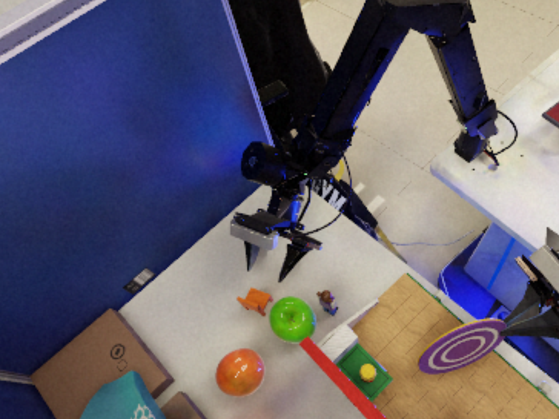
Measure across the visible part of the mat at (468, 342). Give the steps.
Real size ≈ 12.8 cm
Endpoints: (419, 367), (504, 325)
Size in the image = √((504 - 419)² + (367 - 325)²) = 95 px
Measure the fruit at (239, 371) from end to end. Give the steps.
Real size ≈ 7.3 cm
Endpoints: (224, 356), (257, 389)
Size in the image = √((257 - 224)² + (389 - 356)²) = 47 px
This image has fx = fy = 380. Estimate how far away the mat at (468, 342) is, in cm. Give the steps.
Distance from the camera = focal length · real size / size in the image = 380 · 12.8 / 95 = 51.2 cm
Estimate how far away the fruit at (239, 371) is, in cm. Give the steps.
Distance from the camera = focal length · real size / size in the image = 380 · 7.3 / 47 = 59.0 cm
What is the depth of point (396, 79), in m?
1.94
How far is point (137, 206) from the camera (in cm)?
60.6
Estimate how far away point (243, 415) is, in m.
0.63
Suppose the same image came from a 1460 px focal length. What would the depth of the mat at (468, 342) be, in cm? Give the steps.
Distance from the camera = focal length · real size / size in the image = 1460 · 12.8 / 95 = 196.7 cm
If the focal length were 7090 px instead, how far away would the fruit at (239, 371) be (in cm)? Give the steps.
Distance from the camera = focal length · real size / size in the image = 7090 · 7.3 / 47 = 1101.2 cm
